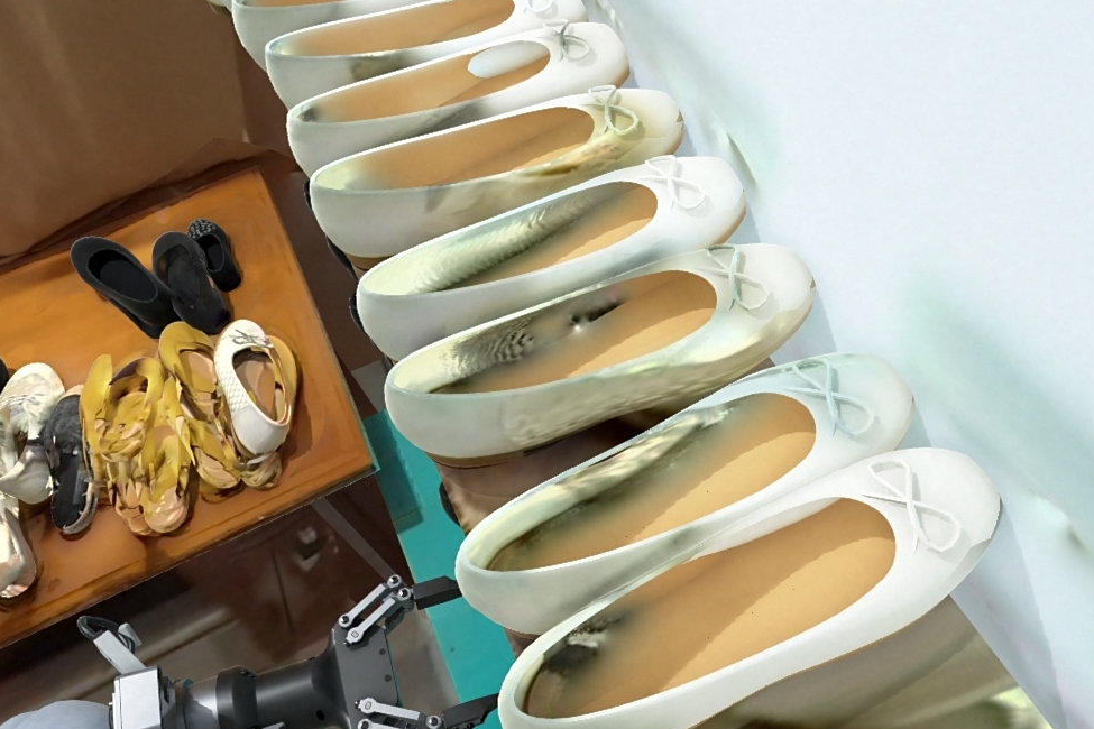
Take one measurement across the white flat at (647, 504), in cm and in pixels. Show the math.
True size ≈ 24.3 cm
Opposite edges: (466, 600), (897, 372)
Size in the image = √((897 - 466)² + (600 - 372)²) = 488 px
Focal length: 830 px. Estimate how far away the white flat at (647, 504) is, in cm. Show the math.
Distance = focal length × true size / size in the image = 830 × 24.3 / 488 = 41.3 cm
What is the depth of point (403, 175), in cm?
56.3
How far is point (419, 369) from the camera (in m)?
0.460
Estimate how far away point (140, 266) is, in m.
1.302
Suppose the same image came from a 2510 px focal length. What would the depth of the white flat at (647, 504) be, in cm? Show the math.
Distance = focal length × true size / size in the image = 2510 × 24.3 / 488 = 125.0 cm
